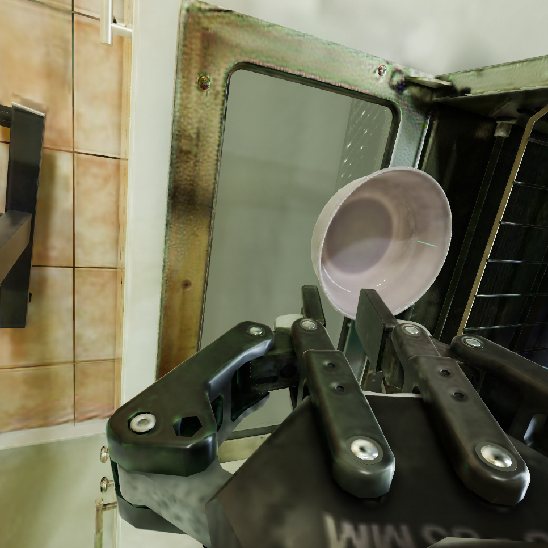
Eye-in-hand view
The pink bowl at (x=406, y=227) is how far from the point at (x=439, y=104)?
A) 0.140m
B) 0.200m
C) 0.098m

C) 0.098m

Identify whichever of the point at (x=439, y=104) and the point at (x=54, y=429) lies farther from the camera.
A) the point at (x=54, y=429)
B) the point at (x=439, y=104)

A) the point at (x=54, y=429)

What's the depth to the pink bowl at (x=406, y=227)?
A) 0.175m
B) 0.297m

B) 0.297m

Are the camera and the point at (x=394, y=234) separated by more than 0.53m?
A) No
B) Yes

A) No

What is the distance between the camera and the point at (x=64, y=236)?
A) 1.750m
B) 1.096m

B) 1.096m

